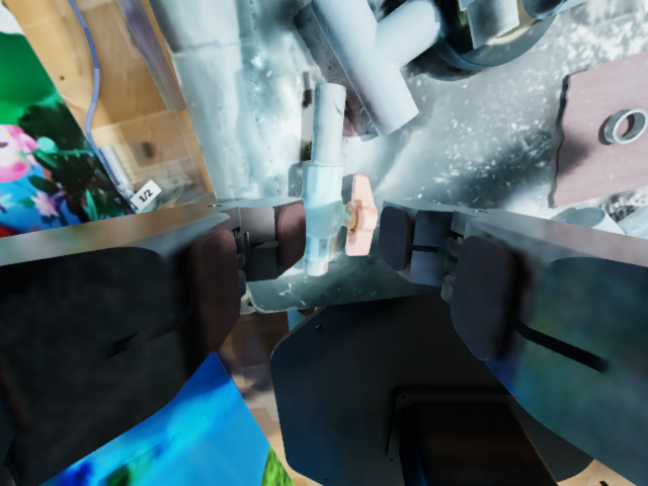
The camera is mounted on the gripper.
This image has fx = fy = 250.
- What's the distance to point 313,139 from the camera position? Measure in mm.
- ~165 mm.
- Range to the reddish-brown sandpaper sheet at 592,168? Measure in mm.
- ~173 mm.
- is point 491,395 behind point 571,159 depth-wise
- Yes.
- What's the z-distance of the small grey ring at 613,126 from the camera? Measure in mm.
- ~156 mm.
